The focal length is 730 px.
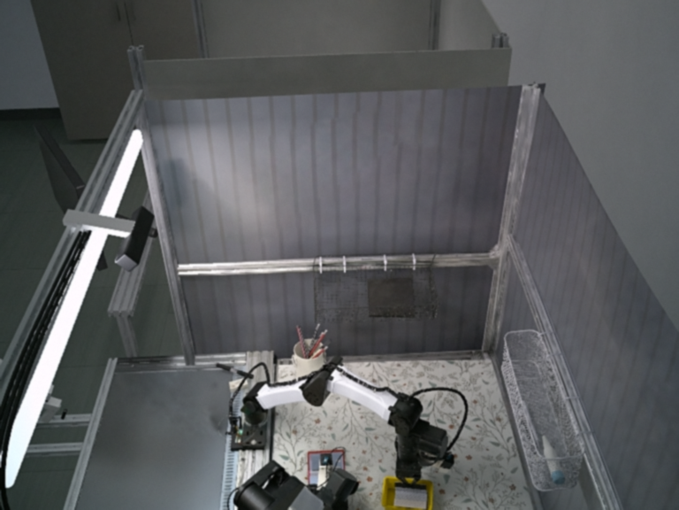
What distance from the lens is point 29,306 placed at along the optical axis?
1.180m

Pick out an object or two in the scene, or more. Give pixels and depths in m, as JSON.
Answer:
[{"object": "white mesh basket", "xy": [506, 363], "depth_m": 1.812}, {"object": "black wire basket", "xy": [316, 303], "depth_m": 2.168}]

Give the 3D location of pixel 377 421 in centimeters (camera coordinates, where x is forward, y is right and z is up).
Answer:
(219.7, 11.6, -50.3)

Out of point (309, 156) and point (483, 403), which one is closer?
point (309, 156)

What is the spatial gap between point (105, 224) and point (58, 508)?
6.308 feet

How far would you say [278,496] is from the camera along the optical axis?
1515 millimetres

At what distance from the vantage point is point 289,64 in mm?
2102

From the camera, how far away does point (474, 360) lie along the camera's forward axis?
94.13 inches

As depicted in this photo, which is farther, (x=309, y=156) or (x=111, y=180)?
(x=309, y=156)

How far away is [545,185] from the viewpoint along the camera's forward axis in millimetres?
1873

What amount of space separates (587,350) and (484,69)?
936mm

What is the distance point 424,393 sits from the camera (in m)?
2.283

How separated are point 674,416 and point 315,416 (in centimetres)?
122.6

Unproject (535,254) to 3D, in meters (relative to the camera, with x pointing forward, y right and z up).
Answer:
(1.971, 0.530, 0.001)

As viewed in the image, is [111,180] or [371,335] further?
[371,335]

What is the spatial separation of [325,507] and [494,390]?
78.9cm

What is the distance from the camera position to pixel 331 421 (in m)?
2.200

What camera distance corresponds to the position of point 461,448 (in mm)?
2110
